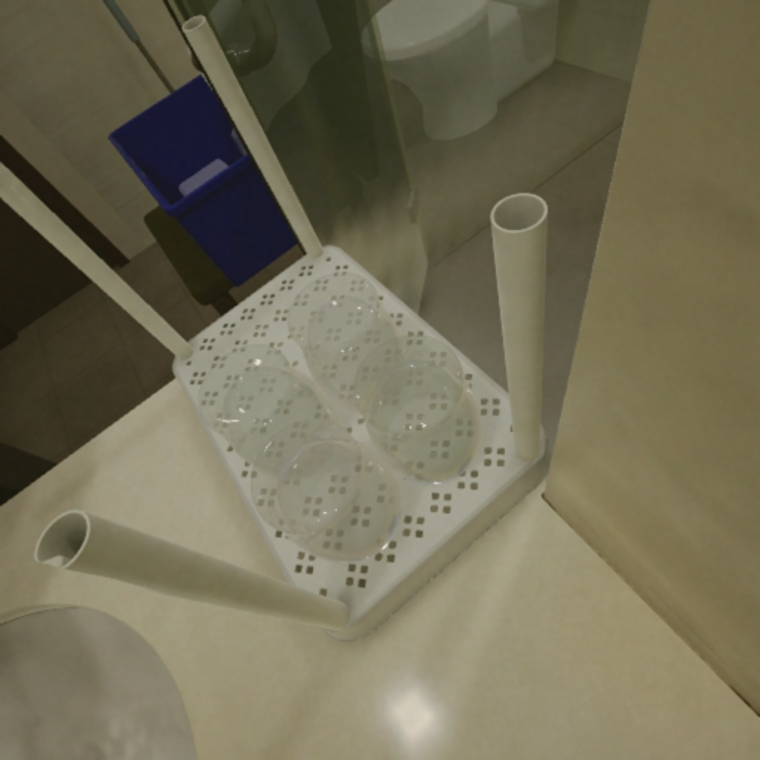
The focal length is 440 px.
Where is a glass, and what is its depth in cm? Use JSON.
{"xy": [362, 509], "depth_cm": 22.9}
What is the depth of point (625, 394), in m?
0.139
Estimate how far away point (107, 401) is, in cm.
155.2
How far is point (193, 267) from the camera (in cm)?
108.3
